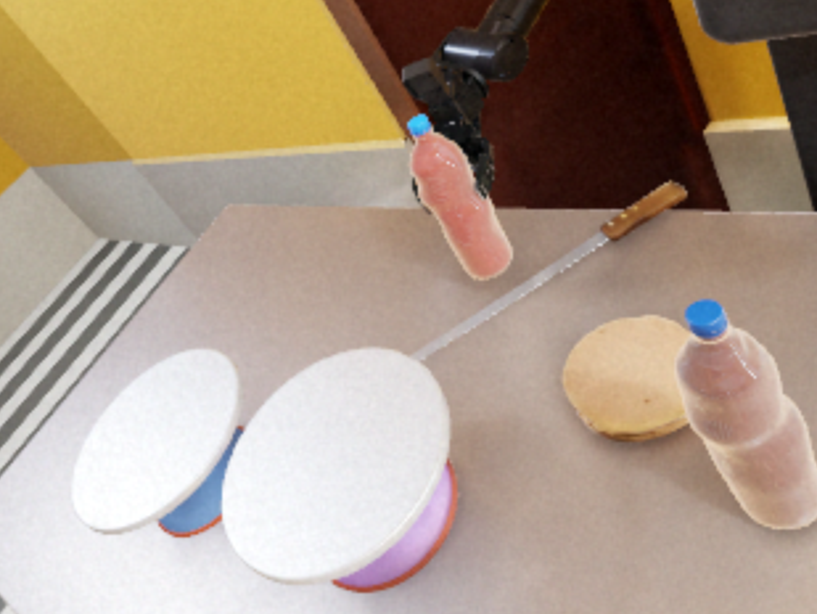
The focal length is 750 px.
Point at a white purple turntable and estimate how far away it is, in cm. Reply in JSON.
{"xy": [337, 424], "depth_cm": 93.1}
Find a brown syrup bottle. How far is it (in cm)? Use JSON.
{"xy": [736, 393], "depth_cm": 59.0}
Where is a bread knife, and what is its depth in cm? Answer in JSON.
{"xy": [627, 218], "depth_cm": 108.1}
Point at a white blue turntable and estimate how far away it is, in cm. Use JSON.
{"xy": [178, 419], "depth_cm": 111.8}
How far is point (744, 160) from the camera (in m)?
1.597
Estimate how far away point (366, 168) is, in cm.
245.3
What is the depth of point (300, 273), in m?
1.476
